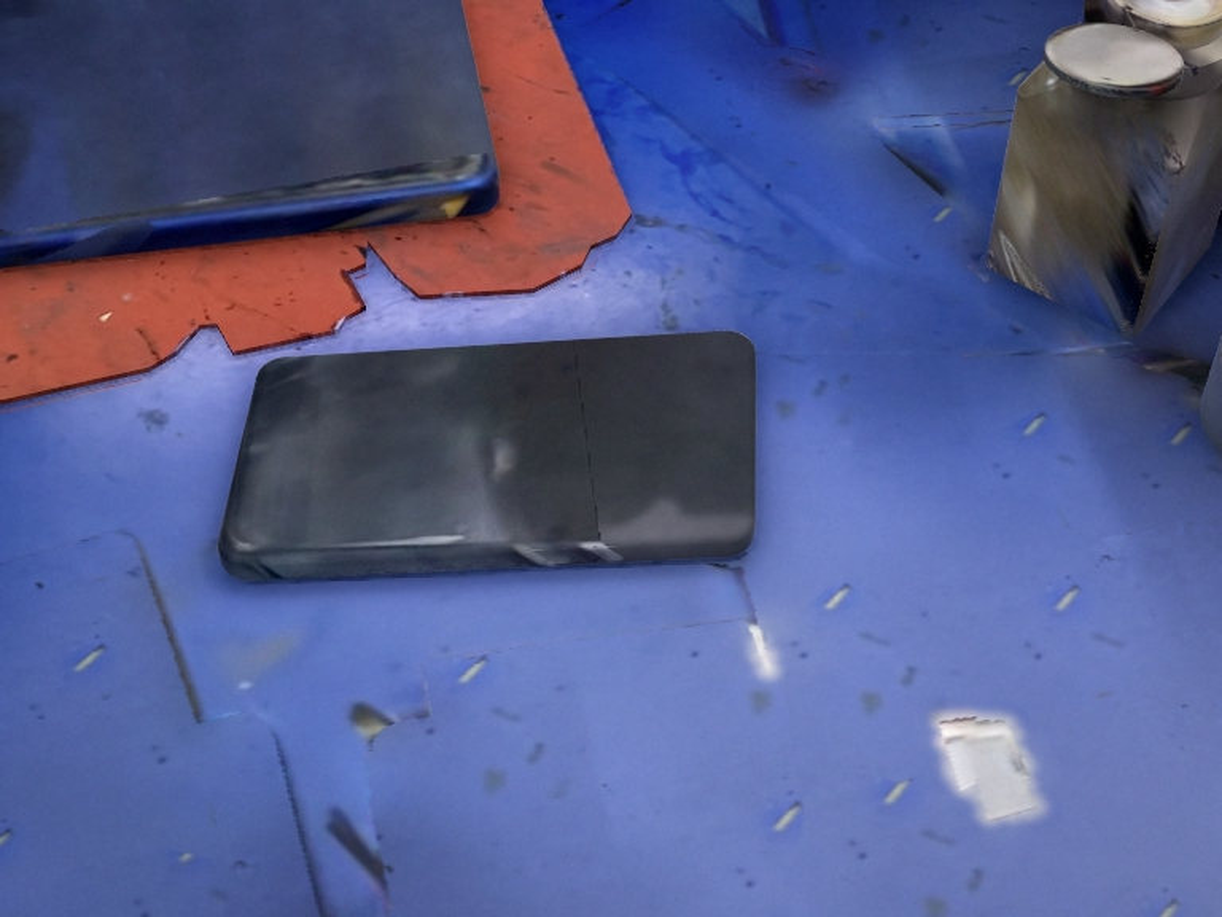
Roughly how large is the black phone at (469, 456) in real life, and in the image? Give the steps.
True size ~ 13.8 cm
Opposite edges: (235, 468), (755, 442)
Apparent size = sqrt((755 - 235)**2 + (468 - 442)**2) = 521 px
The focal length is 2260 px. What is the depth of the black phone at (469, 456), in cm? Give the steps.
Depth = focal length * true size / apparent size = 2260 * 13.8 / 521 = 59.9 cm
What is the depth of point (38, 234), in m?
0.65
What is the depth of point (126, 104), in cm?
67.9
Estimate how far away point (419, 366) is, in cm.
62.2
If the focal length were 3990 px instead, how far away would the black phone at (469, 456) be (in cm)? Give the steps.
Depth = focal length * true size / apparent size = 3990 * 13.8 / 521 = 105.7 cm
